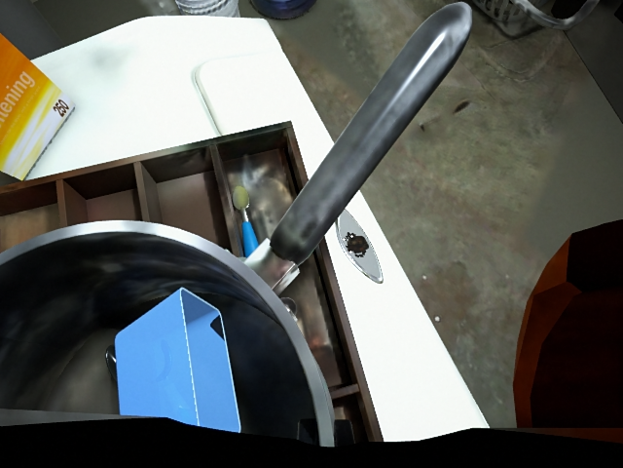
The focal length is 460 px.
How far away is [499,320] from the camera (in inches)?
50.05

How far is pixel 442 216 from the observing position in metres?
1.38

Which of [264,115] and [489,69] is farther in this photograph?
[489,69]

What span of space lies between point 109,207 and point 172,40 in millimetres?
214

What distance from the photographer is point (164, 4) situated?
1701 millimetres

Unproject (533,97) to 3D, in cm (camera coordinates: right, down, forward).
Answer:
(72.4, -44.2, 149.0)

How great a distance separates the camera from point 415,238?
136.0 centimetres

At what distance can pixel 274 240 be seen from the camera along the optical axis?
19.1 cm

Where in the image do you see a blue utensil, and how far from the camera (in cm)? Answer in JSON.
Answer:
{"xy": [247, 236], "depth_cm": 40.3}

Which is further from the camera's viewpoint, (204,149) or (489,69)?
(489,69)

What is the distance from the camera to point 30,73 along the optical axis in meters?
0.42

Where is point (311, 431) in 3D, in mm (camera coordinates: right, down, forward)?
(0, 75, 175)

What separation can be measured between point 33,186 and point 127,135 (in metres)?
0.11

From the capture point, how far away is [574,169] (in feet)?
4.60

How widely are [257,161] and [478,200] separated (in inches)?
43.39

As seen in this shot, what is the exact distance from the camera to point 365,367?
410mm

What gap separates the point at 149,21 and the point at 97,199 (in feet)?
0.75

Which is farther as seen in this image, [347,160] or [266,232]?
[266,232]
